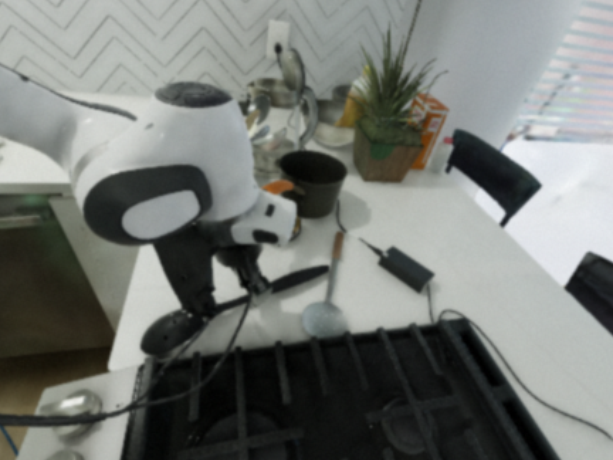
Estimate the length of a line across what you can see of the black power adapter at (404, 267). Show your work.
Physical size: about 10.8 cm
Edges: (383, 252), (427, 283)
Apparent size = sqrt((427 - 383)^2 + (283 - 252)^2) = 54 px
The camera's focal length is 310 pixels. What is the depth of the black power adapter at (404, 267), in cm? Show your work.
Depth = focal length * physical size / apparent size = 310 * 10.8 / 54 = 62.0 cm
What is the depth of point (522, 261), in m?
0.769
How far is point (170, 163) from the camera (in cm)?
28.0
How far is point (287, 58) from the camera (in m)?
0.755
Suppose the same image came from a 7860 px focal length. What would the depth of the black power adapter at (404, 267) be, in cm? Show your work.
Depth = focal length * physical size / apparent size = 7860 * 10.8 / 54 = 1572.0 cm
